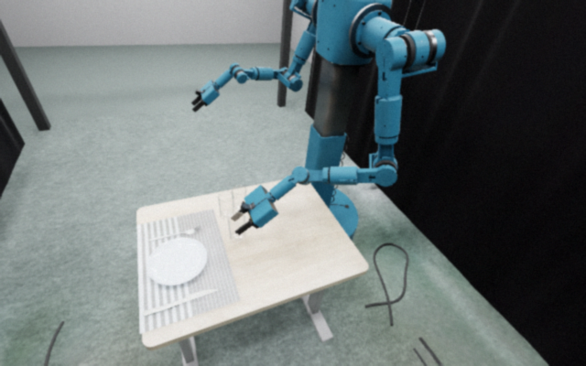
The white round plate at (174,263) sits 1.052 m from the camera.
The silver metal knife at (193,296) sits 0.972 m from the camera.
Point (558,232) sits 1.151 m from the camera.
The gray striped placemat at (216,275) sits 1.041 m from the camera.
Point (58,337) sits 1.388 m from the camera.
